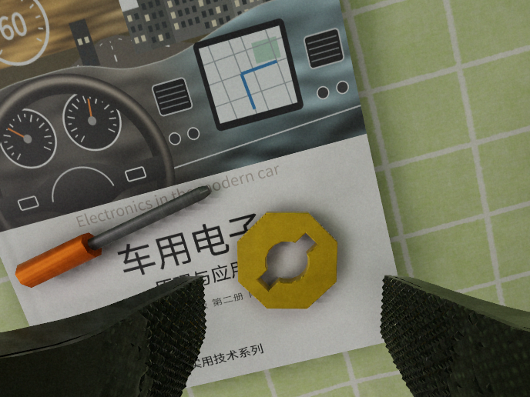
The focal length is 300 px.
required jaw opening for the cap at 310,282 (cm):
4.6
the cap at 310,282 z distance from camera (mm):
141
